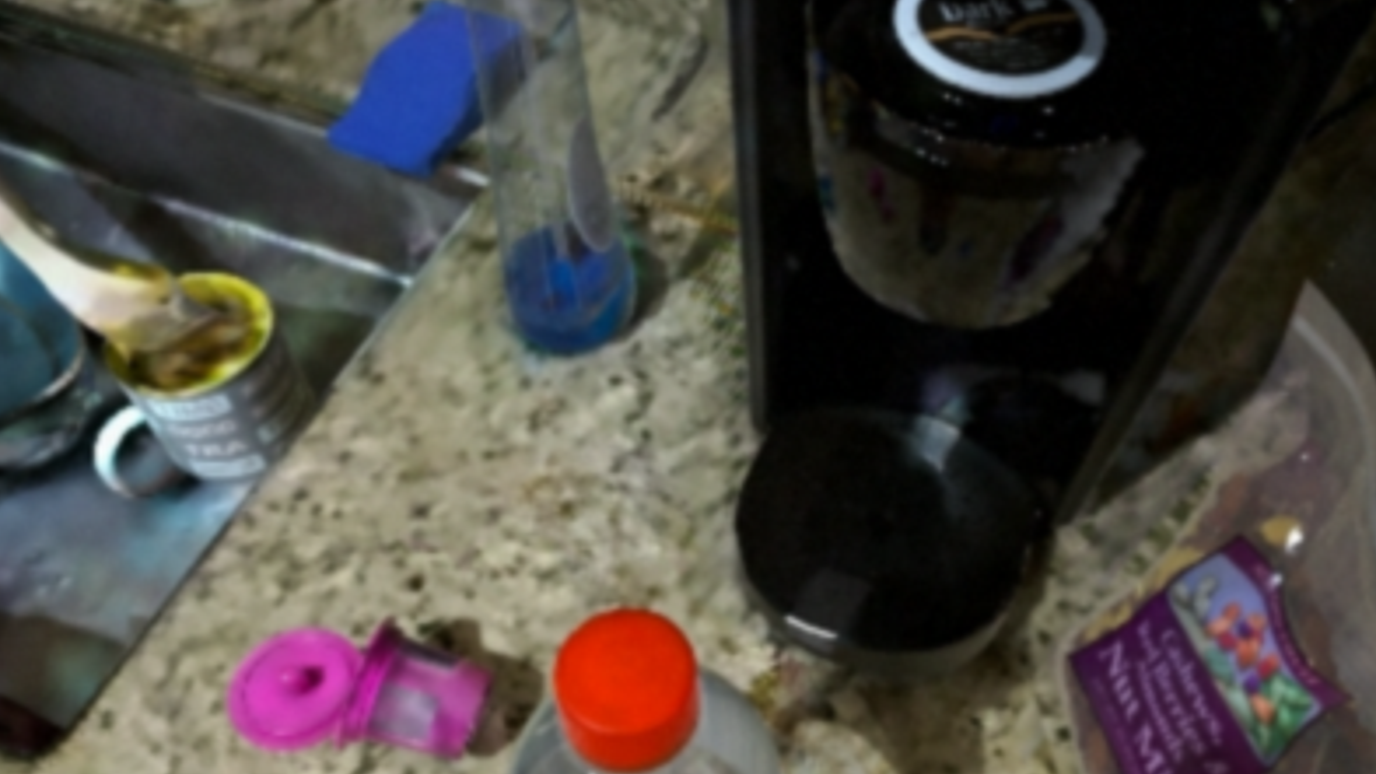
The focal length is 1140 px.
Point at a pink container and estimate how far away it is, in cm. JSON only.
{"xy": [418, 688], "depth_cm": 41.4}
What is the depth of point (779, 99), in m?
0.36
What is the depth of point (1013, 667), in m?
0.48
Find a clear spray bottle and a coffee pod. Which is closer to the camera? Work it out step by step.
Clear spray bottle: pixel (575, 232), depth ≈ 49.8 cm
Coffee pod: pixel (989, 33), depth ≈ 28.1 cm
Depths: 28.1 < 49.8
Answer: coffee pod
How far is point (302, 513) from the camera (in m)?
0.50
